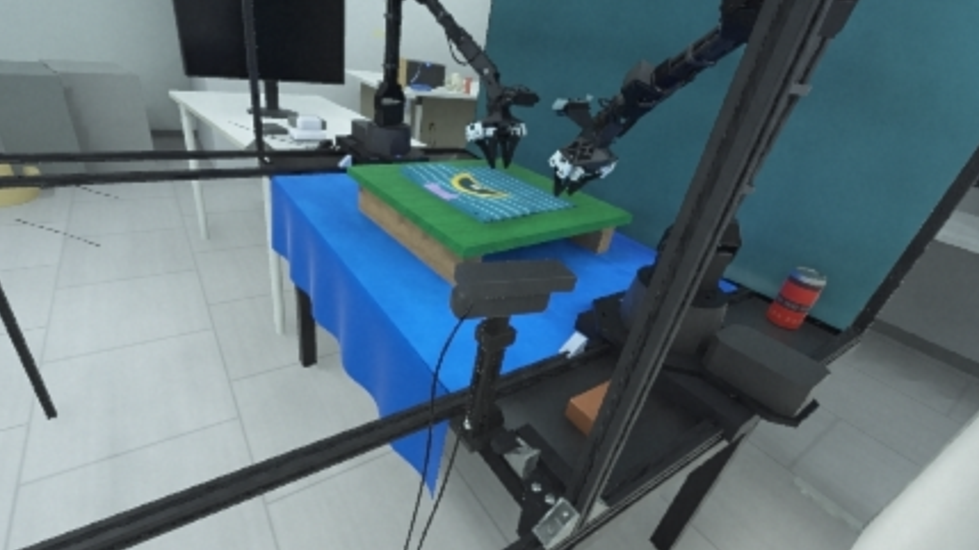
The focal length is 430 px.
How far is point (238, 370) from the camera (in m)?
1.511
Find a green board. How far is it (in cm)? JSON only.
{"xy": [414, 213], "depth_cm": 76.6}
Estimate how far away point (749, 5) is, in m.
0.476
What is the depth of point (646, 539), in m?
1.179
